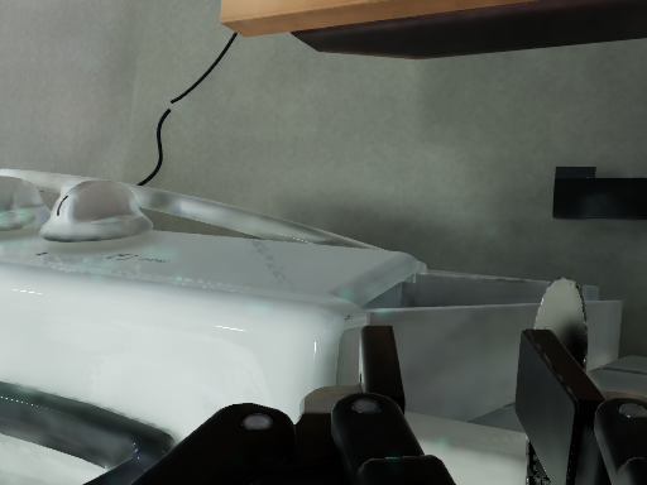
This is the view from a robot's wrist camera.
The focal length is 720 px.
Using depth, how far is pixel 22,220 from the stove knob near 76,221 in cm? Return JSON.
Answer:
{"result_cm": 5.8}
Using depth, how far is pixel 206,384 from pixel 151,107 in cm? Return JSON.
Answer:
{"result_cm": 133.1}
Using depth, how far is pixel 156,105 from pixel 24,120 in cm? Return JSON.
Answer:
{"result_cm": 39.7}
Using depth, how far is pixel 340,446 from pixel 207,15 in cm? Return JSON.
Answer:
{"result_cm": 144.0}
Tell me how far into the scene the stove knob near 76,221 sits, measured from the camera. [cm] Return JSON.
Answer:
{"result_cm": 34.7}
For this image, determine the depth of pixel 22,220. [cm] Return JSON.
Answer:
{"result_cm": 38.6}
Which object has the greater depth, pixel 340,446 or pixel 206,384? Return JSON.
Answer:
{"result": "pixel 206,384"}
